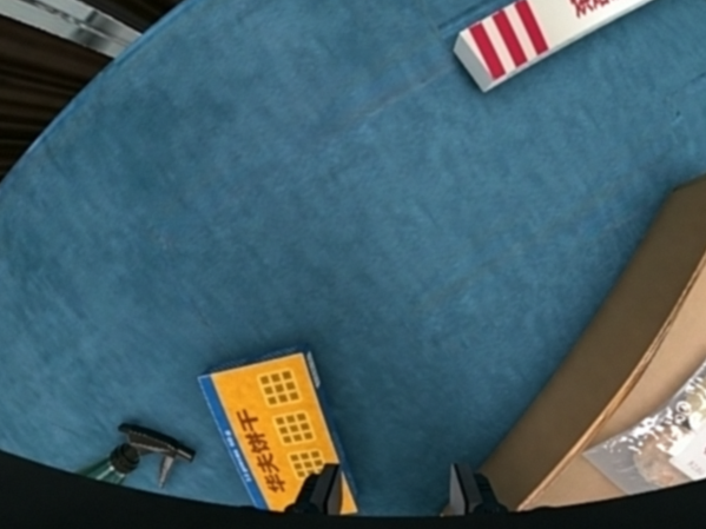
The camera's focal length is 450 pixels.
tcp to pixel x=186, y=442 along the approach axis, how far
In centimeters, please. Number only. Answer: 20.3
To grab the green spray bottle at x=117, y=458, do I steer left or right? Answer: left
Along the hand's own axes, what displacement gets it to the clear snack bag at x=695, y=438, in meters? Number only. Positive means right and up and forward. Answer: (0.271, -0.068, 0.152)
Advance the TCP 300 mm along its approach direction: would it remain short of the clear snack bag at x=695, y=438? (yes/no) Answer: No.
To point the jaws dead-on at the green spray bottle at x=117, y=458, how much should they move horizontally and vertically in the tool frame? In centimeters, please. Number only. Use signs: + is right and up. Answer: (-27.3, -10.0)
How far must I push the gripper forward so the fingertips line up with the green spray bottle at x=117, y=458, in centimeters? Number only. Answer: 17.7
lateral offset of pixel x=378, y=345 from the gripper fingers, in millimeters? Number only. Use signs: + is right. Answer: -15
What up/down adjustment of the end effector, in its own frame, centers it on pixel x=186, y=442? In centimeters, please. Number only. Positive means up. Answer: -8.2
